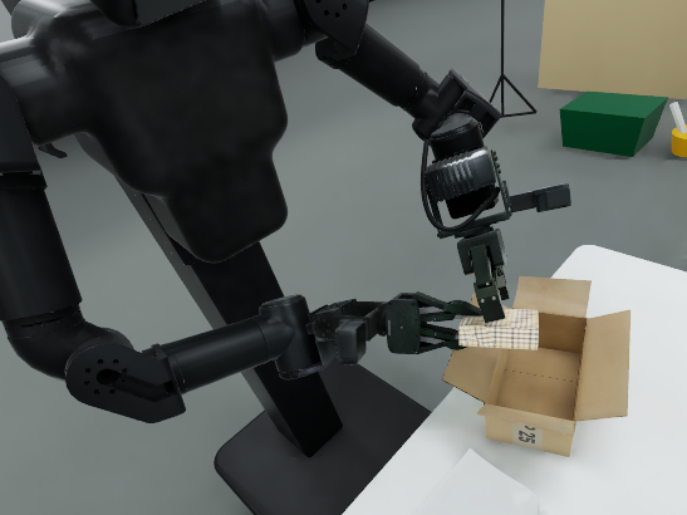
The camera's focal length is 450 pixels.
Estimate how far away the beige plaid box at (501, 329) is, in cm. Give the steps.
Real size ≈ 10.0 cm
Edge pixels: (459, 329), (538, 329)
Size in the image = 538 − 459 = 79 px
Depth = focal length × real size ÷ size in the image = 450 × 10.0 ÷ 79 = 57.0 cm
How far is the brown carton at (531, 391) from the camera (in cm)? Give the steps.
Real size ≈ 28.4 cm
Edge pixels: (489, 439), (600, 315)
Size in the image = √((600 − 489)² + (439 − 315)²) = 166 px
Depth = focal length × real size ÷ size in the image = 450 × 28.4 ÷ 166 = 77.0 cm
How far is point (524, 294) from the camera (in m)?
0.84
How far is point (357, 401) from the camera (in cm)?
153.0
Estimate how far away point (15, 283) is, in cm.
49.2
